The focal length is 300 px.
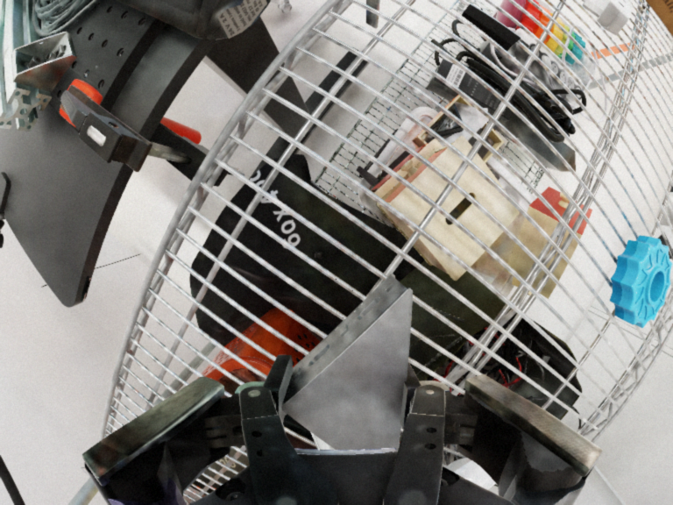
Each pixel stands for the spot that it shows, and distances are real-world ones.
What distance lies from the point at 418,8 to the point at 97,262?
1.38 meters

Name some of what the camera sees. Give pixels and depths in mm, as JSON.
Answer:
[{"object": "blue round ring", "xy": [641, 304], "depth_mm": 162}, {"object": "grey triangular bracket", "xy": [347, 385], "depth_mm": 112}]

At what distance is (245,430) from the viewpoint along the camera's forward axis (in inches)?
2.72

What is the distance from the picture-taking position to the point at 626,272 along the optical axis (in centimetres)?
17.0

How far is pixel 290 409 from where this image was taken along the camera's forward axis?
0.11 meters

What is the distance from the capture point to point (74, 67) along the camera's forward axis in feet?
0.44

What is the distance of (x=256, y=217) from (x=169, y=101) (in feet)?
1.03

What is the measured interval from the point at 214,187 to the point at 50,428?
81.0 centimetres

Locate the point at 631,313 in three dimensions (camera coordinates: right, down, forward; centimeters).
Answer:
(26.2, 5.4, 16.6)

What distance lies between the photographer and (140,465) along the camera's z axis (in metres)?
0.05

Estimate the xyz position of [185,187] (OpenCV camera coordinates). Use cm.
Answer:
(-50.6, -21.9, 89.0)

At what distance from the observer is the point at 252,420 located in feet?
0.24

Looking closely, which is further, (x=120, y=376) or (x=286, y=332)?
(x=286, y=332)

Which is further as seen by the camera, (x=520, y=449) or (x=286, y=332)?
(x=286, y=332)

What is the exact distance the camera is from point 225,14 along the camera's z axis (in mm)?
109

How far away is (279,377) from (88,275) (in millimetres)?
191

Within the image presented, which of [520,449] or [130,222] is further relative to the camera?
[130,222]

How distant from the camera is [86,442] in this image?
0.32 m
